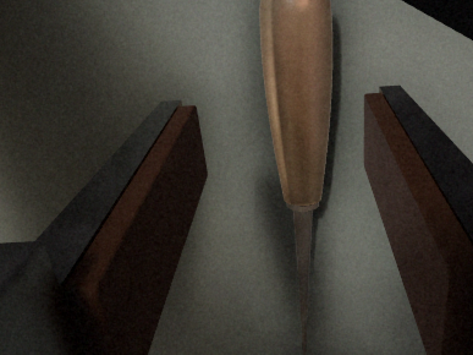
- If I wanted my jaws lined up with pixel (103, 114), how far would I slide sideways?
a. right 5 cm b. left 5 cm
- b
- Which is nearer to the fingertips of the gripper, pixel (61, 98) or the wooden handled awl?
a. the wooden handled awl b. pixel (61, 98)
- a
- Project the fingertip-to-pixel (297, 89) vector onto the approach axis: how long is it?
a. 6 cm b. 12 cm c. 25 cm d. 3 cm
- d
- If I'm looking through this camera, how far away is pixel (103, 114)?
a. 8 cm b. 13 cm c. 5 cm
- b
